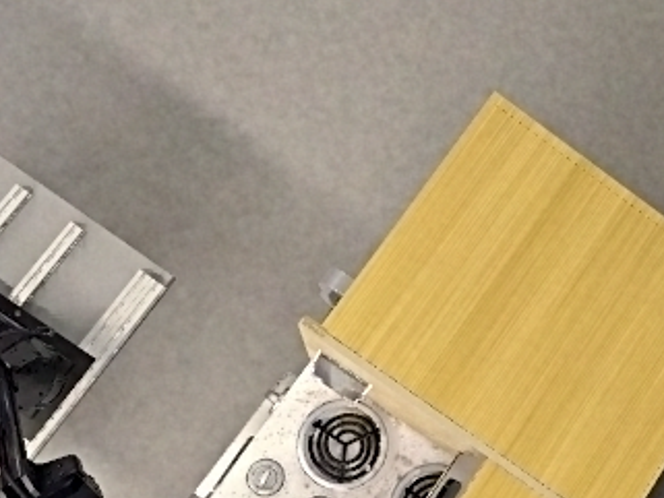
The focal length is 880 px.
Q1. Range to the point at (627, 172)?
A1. Approximately 6.6 feet.

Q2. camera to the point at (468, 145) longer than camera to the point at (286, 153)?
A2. Nope.

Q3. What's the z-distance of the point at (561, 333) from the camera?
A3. Approximately 2.9 feet.

